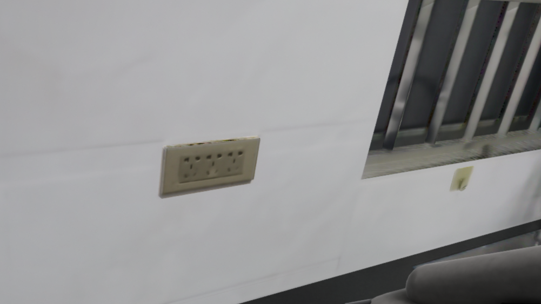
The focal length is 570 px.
<question>please estimate depth for the beige wall socket at x=181, y=164
[cm] No need to be exact. Don't use digits.</question>
<answer>Eighty-one centimetres.</answer>
<question>Which sits further from the lens, point x=258, y=143 or point x=444, y=297?</question>
<answer>Point x=258, y=143.</answer>
<question>Seen from the camera, which is farther off, point x=473, y=283 or point x=161, y=192?</question>
<answer>Point x=161, y=192.</answer>
<question>What's the depth of point x=524, y=279 in this frame? [cm] No need to be exact. Don't use digits.</question>
<answer>Thirty centimetres.</answer>
<question>From this vantage point, how far off is point x=233, y=156? [cm] No need to be exact. Don't use digits.</question>
<answer>Eighty-six centimetres.</answer>
<question>what is distance of point x=504, y=252 to the camera
[cm] No need to be exact. Don't use digits.</question>
<answer>Thirty-two centimetres.</answer>
<question>how far is it point x=524, y=279 to the beige wall socket at x=181, y=164
[cm] No need to be exact. Don't use digits.</question>
<answer>Fifty-eight centimetres.</answer>
